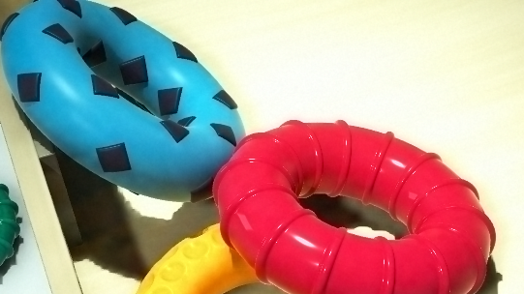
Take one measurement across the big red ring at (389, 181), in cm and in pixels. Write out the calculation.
Actual size: about 9.3 cm
Edge pixels: (213, 186), (490, 254)
Size in the image = sqrt((490 - 213)^2 + (254 - 186)^2) = 285 px
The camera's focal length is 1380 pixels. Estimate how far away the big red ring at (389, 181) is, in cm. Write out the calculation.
Depth = focal length * actual size / size in the image = 1380 * 9.3 / 285 = 45.0 cm
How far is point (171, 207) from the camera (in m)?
0.505
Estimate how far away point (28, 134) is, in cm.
46.3
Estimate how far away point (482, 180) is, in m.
0.504
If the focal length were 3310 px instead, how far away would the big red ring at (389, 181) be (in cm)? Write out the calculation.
Depth = focal length * actual size / size in the image = 3310 * 9.3 / 285 = 108.0 cm
